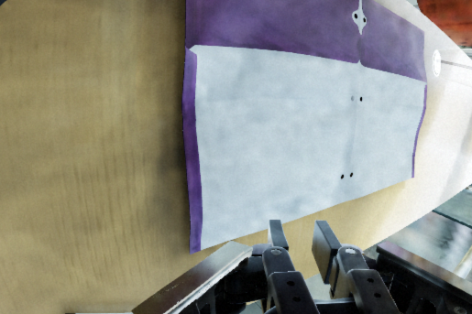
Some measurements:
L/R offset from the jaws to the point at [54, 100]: Left: 6.7 inches.
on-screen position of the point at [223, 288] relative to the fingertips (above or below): Below.
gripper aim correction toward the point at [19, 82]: Left: 7.6 inches / up: 4.1 inches.
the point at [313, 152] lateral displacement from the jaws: Right: 1.8 inches.
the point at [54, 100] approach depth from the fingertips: 0.9 inches.
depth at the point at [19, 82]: 6.1 inches.
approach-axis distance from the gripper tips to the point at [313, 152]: 6.7 inches.
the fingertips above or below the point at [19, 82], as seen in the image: Below.
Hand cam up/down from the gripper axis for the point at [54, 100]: Up.
